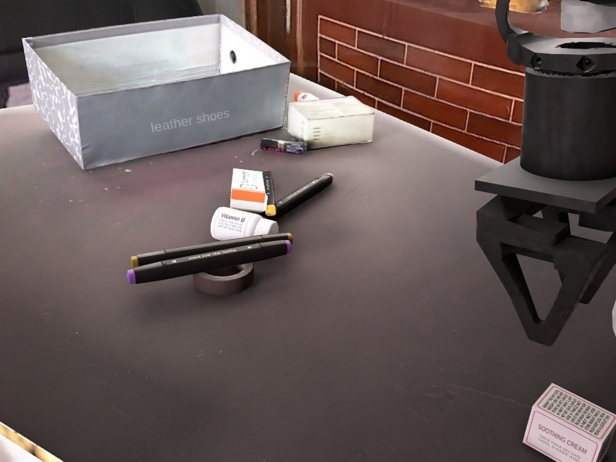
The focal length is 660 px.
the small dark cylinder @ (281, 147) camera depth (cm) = 87.6
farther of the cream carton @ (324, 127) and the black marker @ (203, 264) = cream carton
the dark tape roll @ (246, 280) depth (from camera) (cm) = 58.9
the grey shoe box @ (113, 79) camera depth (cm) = 96.9
